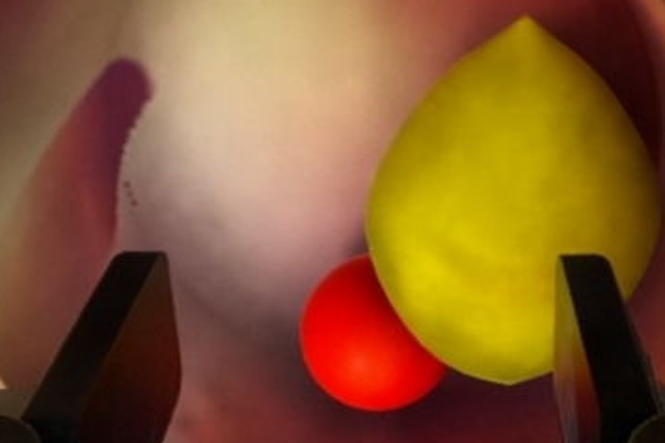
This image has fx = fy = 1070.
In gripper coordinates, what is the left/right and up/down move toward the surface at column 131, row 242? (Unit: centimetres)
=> left 4.7, down 1.5
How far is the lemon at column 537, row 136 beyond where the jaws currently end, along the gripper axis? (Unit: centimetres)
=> 1.4
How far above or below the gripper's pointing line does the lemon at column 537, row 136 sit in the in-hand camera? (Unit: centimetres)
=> up 1.9
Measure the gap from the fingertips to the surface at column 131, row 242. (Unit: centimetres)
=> 7.1
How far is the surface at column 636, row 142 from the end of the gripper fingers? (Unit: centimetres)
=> 4.8
